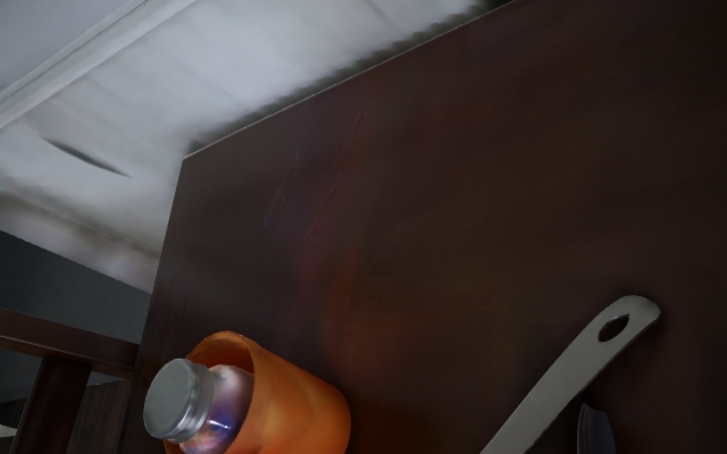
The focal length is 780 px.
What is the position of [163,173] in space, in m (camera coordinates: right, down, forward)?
(-0.210, -0.057, 0.822)

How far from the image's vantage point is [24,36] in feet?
2.149

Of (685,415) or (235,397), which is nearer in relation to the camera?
(685,415)

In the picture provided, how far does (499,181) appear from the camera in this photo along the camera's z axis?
0.462 m

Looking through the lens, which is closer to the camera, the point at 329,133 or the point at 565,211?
the point at 565,211

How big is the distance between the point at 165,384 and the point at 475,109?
25.2 centimetres

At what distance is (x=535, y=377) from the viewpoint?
393mm

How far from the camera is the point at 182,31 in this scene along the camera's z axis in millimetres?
617

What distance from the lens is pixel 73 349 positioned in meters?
0.663

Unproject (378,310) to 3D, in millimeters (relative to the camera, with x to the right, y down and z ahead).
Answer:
(9, 52, 485)

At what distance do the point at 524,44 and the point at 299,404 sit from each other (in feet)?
0.856

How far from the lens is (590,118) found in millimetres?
436

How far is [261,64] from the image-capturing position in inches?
25.33

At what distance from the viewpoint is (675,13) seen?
0.427 metres

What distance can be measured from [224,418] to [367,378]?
99 millimetres

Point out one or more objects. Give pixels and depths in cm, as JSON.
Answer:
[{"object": "utensil", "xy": [585, 356], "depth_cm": 35.8}, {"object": "chair", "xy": [53, 408], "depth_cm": 65.3}]

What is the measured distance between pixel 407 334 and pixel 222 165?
0.292 m
